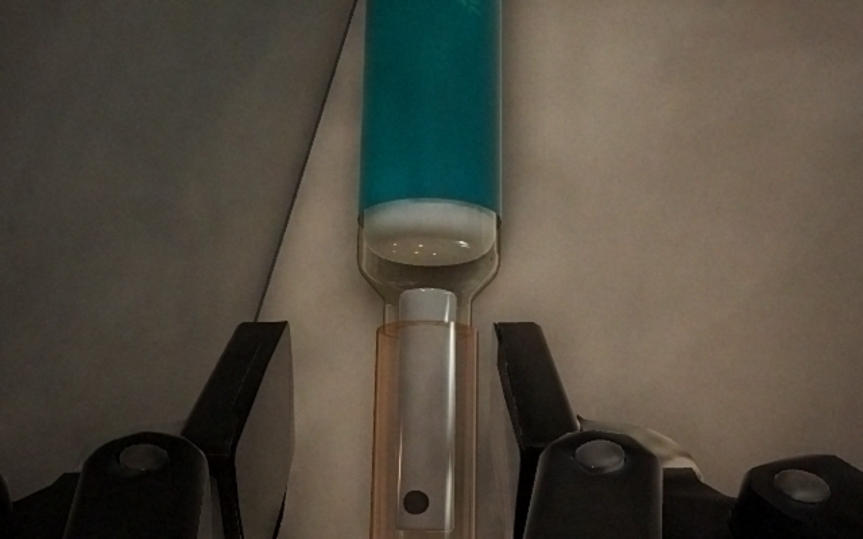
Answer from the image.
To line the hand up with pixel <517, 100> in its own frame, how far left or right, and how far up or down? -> 2.1 cm to the right, then 3.4 cm up
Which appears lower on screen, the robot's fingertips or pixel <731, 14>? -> the robot's fingertips
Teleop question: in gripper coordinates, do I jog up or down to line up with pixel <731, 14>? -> up
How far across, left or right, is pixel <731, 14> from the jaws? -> 5.6 cm to the right
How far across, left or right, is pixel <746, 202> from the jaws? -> 5.6 cm to the right
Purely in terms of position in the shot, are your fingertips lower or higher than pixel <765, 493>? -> higher
